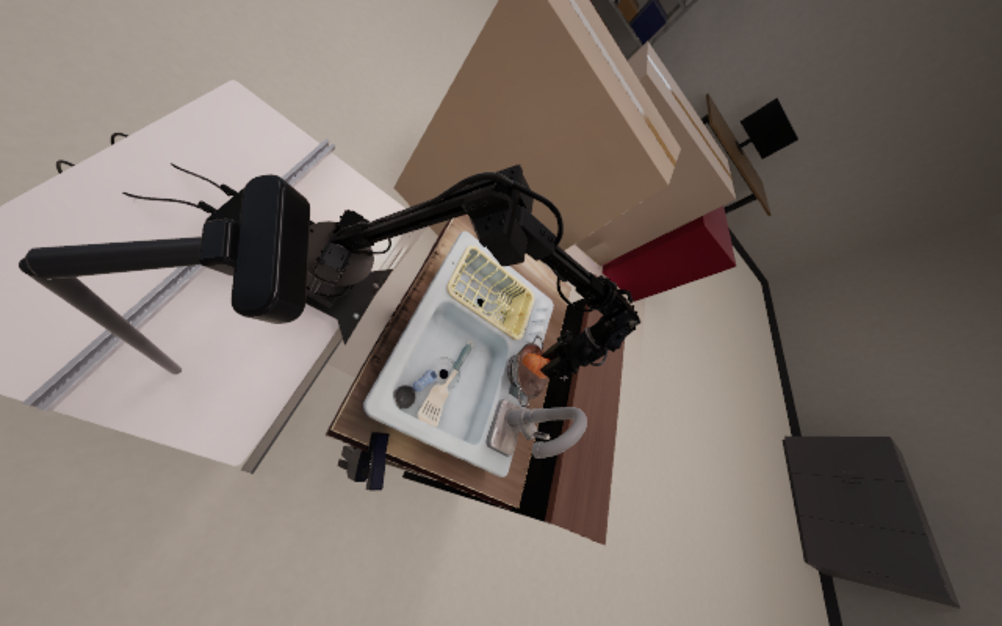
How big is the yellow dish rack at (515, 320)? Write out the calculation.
Physical size ~ 18.9 cm
Edge pixels: (455, 266), (529, 316)
Apparent size = sqrt((529 - 455)**2 + (316 - 266)**2) = 89 px
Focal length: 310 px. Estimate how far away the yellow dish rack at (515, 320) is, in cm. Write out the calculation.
Depth = focal length * physical size / apparent size = 310 * 18.9 / 89 = 65.8 cm
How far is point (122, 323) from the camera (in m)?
0.239
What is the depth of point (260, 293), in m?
0.172
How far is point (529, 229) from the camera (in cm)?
34.6
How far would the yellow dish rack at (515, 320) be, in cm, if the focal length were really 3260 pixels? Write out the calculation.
Depth = focal length * physical size / apparent size = 3260 * 18.9 / 89 = 692.3 cm
